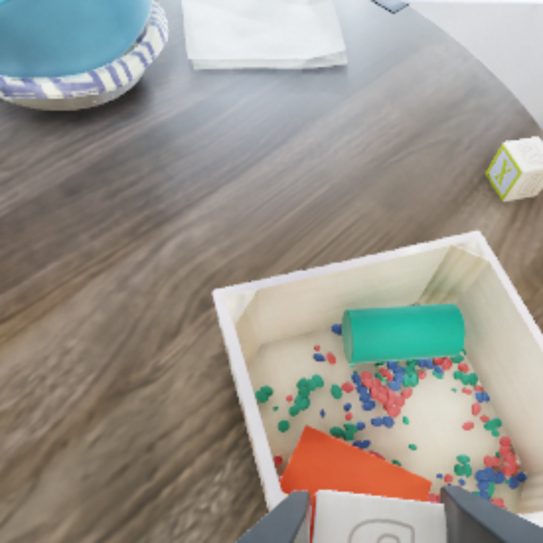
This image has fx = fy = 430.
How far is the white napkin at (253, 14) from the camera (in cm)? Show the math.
Physical size ≈ 12.6 cm
Edge pixels: (183, 14), (335, 14)
Size in pixels = 335 - 183 = 152 px
Depth = focal length × physical size / size in pixels = 430 × 12.6 / 152 = 35.6 cm
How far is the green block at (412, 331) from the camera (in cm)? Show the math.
Physical size ≈ 6.3 cm
Edge pixels: (341, 337), (463, 328)
Size in pixels = √((463 - 341)² + (337 - 328)²) = 122 px
Depth = focal length × physical size / size in pixels = 430 × 6.3 / 122 = 22.2 cm
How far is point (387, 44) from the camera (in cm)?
38.0
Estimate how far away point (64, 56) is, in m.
0.246
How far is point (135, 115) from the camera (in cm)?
30.8
